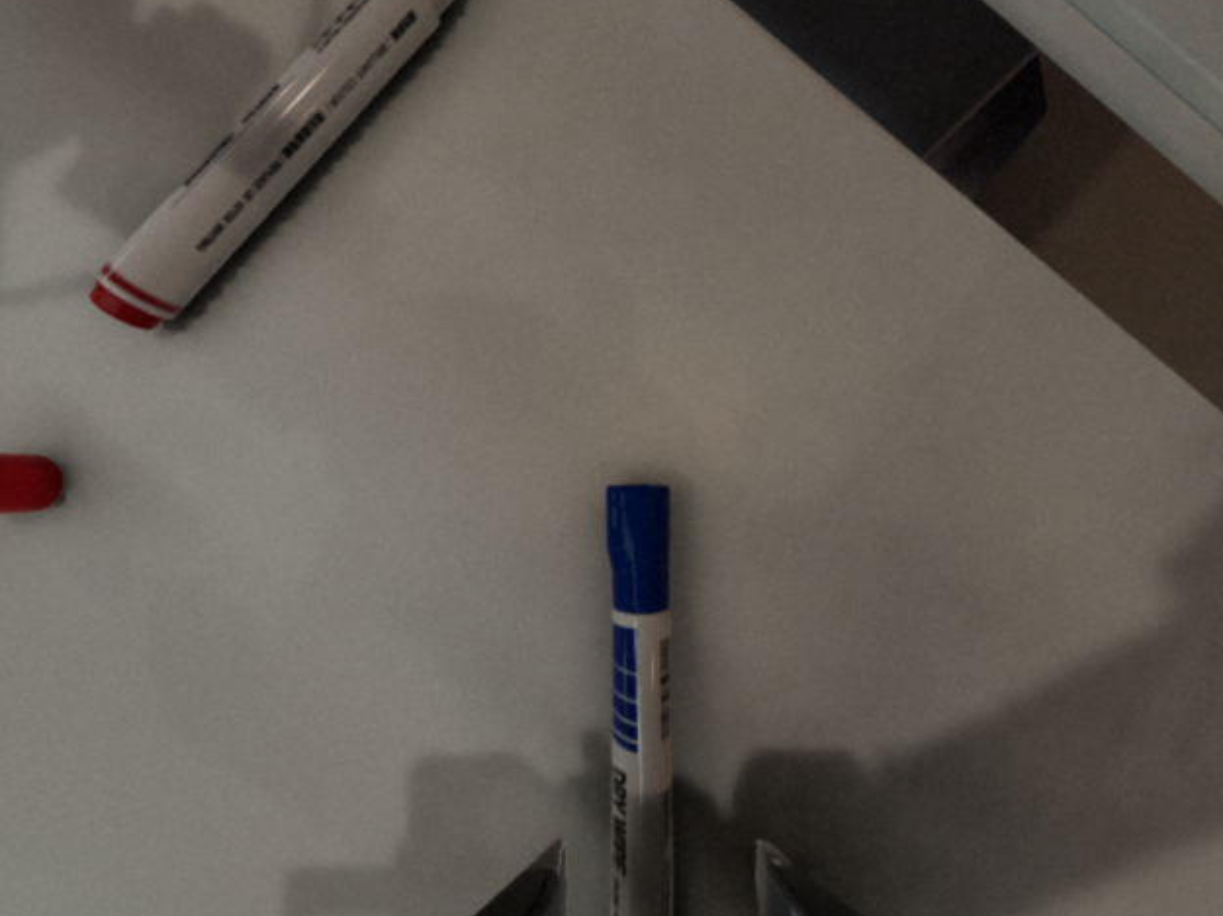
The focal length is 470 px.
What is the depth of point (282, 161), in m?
0.12
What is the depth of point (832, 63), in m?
0.36
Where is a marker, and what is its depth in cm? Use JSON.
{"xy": [633, 856], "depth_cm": 11.0}
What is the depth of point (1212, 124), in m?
0.15
